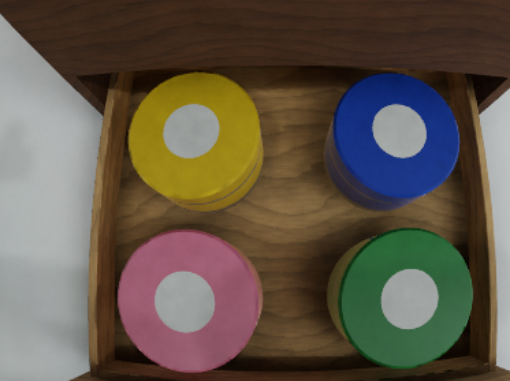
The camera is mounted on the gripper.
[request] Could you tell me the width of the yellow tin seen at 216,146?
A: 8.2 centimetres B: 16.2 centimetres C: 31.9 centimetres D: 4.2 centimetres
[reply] D
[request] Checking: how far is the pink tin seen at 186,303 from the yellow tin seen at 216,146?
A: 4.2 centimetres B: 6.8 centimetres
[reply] A
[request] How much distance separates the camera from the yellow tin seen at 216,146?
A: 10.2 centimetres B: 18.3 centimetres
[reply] A
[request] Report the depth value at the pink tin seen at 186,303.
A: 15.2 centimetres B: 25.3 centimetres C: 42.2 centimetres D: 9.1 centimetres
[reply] D
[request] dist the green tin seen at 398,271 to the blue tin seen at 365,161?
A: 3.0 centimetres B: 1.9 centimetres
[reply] A
